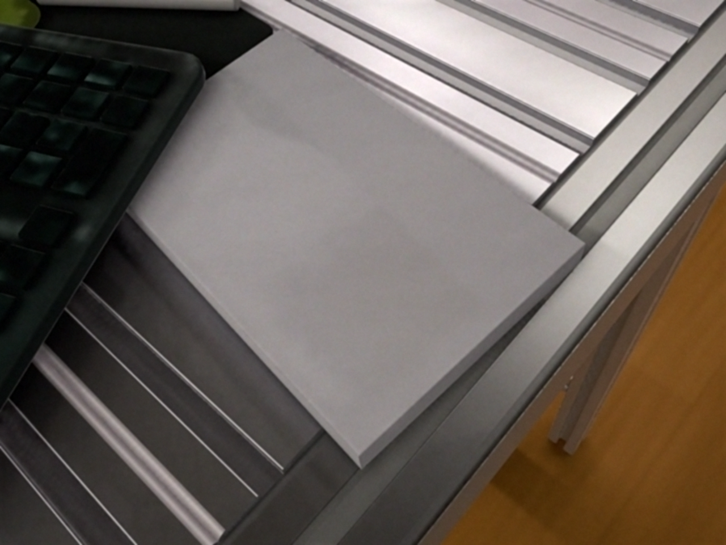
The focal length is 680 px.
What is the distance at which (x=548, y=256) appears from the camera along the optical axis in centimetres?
20.6

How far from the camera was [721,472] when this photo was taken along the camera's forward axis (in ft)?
2.96

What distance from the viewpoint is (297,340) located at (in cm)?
19.6

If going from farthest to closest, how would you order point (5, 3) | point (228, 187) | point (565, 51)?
point (5, 3) > point (565, 51) > point (228, 187)

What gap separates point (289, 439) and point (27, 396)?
0.08 m

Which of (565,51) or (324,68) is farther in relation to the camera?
(565,51)

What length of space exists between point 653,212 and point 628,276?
0.090 ft

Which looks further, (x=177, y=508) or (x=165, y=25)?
(x=165, y=25)

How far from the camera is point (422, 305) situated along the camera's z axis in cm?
20.0

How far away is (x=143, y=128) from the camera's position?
23.6cm

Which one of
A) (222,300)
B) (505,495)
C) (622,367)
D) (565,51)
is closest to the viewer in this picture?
(222,300)

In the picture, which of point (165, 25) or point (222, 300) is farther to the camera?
point (165, 25)

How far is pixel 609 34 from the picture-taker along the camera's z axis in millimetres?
280

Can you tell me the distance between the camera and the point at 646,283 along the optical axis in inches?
22.99

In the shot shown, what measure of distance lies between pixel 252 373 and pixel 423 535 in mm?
68

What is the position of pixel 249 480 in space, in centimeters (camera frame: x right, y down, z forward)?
(-3.3, 6.1, 20.0)

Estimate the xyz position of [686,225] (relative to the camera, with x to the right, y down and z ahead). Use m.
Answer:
(0.123, -0.018, 0.258)

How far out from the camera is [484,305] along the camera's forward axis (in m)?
0.20

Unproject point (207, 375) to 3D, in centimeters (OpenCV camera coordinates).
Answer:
(-4.7, 3.1, 20.6)

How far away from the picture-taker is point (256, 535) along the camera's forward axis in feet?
0.59

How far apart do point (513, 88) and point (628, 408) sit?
0.81 m

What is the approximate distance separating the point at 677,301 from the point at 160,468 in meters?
1.02

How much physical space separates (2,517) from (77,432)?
0.03m
